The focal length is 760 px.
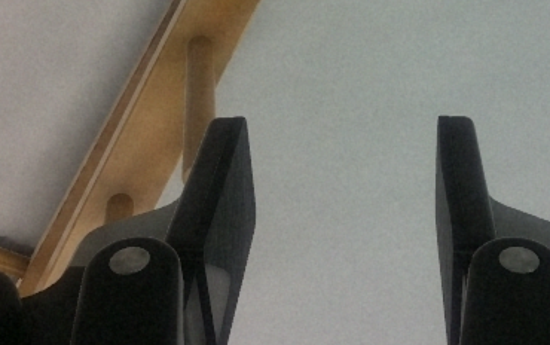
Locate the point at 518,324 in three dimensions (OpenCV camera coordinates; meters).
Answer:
(0.027, 0.017, 0.083)

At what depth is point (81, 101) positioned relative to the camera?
1.030 ft

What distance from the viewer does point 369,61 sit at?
1.021 feet

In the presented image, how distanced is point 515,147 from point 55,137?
0.197 m

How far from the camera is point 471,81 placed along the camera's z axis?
1.046 ft

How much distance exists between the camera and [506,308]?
8.5cm

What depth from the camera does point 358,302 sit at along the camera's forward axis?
38.0cm

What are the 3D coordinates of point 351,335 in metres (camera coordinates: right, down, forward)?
(0.039, 0.081, 0.391)

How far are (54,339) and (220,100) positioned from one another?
22.5 cm

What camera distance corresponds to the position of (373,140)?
33.1 centimetres

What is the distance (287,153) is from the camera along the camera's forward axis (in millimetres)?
332

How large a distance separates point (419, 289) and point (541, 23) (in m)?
0.146

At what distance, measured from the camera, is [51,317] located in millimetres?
101

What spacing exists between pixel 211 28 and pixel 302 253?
0.473 ft

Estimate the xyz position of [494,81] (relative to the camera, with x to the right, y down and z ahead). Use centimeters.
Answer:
(9.5, -3.9, 31.9)

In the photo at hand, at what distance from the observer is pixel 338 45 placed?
30.7cm
